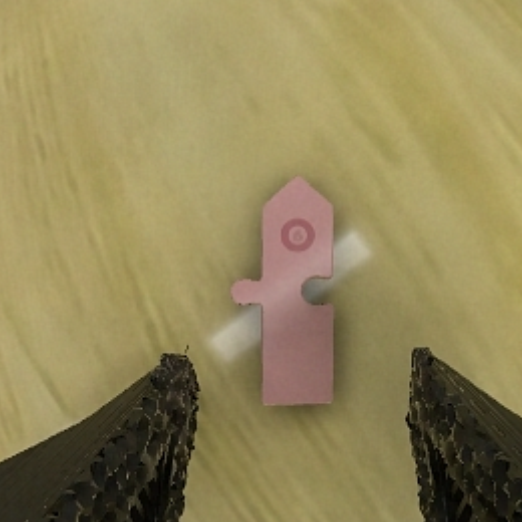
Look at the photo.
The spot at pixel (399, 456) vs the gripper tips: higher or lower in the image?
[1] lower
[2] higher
[1] lower
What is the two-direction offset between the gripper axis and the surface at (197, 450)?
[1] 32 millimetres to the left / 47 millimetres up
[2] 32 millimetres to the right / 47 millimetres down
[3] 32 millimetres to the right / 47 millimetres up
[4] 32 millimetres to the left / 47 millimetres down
[4] 32 millimetres to the left / 47 millimetres down
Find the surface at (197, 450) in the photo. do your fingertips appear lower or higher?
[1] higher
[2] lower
[1] higher
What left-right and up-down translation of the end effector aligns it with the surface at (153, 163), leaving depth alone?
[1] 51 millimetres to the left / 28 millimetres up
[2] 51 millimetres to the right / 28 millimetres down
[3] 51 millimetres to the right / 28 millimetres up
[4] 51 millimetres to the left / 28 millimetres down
[1] 51 millimetres to the left / 28 millimetres up
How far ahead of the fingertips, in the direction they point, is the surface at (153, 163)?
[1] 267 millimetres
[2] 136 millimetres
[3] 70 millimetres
[3] 70 millimetres
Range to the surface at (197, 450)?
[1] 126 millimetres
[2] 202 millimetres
[1] 126 millimetres
